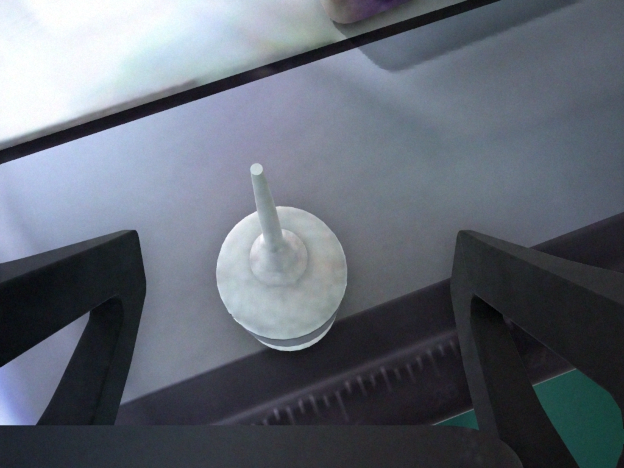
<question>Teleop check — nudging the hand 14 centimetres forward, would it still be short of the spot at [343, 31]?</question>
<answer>no</answer>
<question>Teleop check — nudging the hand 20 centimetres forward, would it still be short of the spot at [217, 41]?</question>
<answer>no</answer>
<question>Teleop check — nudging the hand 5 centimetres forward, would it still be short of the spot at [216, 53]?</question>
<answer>yes</answer>
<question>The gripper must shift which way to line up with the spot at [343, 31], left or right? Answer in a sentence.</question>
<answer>In the photo, the spot at [343, 31] is found to the right of the gripper.</answer>
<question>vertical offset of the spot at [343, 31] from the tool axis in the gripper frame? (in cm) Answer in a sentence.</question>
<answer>For the arm to point straight at the spot at [343, 31], its up/down shift in gripper coordinates is 2.9 centimetres up.</answer>
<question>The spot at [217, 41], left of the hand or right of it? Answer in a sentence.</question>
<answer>Compared with the jaws, the spot at [217, 41] is off to the left.</answer>
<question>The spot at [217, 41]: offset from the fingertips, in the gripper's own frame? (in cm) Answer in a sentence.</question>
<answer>The TCP reaches the spot at [217, 41] after a tool-frame translation of 2.5 centimetres left, 2.7 centimetres up and 7.8 centimetres forward.</answer>
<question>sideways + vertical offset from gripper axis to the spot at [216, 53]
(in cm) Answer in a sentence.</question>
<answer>The in-plane displacement from the gripper axis to the spot at [216, 53] amounts to 2.5 centimetres left and 2.4 centimetres up.</answer>
